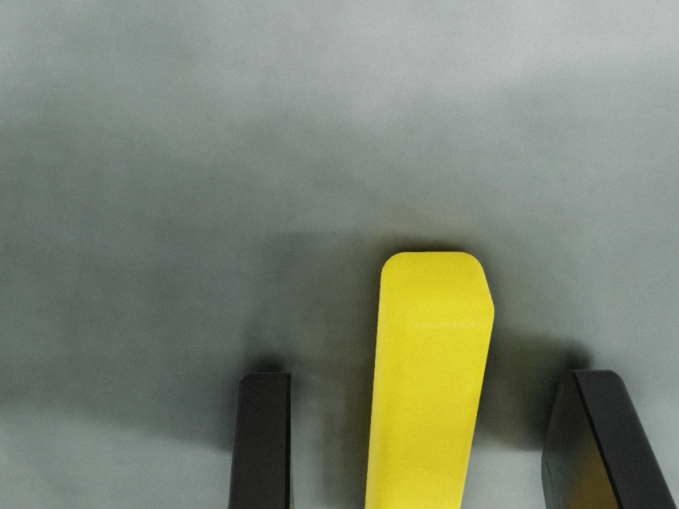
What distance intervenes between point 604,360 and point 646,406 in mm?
12

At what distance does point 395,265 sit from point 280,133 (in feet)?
0.066

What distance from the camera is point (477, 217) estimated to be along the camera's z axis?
0.318 feet

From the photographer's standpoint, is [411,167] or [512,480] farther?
[512,480]

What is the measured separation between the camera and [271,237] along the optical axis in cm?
9.8

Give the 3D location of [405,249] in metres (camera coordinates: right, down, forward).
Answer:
(0.008, -0.001, 0.099)

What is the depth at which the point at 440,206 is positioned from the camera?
3.77 inches

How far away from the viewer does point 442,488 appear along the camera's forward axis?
108 mm

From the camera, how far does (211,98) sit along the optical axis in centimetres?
8.7

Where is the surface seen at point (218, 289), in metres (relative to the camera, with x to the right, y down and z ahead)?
(-0.015, 0.004, 0.102)

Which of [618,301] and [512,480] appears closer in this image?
[618,301]

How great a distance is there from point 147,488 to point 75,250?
0.147 feet

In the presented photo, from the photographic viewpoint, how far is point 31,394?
0.114m

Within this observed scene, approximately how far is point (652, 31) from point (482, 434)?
6.1 centimetres

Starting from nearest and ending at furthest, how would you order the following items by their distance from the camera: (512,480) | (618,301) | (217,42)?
(217,42)
(618,301)
(512,480)

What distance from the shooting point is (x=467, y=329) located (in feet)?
0.300

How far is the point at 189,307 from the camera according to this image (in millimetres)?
104

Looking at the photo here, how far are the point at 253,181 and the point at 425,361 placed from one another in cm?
2.8

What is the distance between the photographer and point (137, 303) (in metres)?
0.104

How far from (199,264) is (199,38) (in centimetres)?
2.8

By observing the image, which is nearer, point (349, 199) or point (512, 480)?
point (349, 199)

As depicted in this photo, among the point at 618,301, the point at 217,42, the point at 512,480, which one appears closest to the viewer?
the point at 217,42

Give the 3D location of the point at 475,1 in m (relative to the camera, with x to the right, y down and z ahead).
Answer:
(0.013, -0.025, 0.082)
